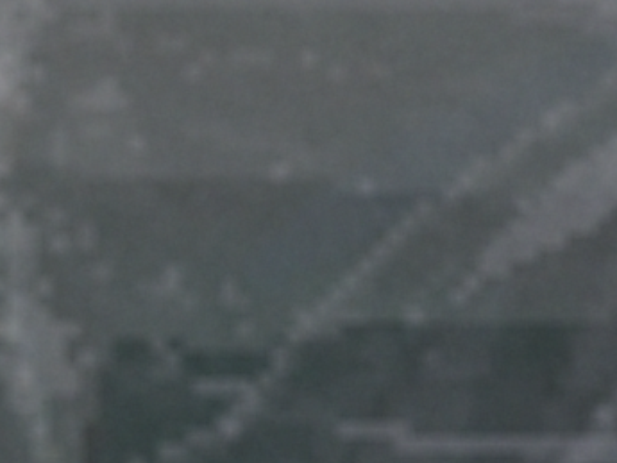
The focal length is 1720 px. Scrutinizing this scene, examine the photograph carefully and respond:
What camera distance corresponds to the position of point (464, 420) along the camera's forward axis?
4.2cm

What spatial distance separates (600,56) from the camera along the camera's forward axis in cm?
3.7

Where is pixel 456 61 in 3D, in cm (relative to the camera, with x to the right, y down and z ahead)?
(0.3, -0.4, 3.7)

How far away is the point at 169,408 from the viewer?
0.043 metres

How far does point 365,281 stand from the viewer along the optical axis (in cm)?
4.0

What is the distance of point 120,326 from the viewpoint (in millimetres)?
42

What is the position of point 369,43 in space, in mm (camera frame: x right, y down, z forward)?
(1, -4, 37)

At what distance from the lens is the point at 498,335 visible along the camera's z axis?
41 mm

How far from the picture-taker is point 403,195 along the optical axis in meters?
0.039

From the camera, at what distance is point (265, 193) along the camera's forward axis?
4.0 cm

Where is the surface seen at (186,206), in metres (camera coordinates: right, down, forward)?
(-0.003, -0.001, 0.040)

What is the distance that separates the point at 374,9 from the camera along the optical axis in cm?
3.7
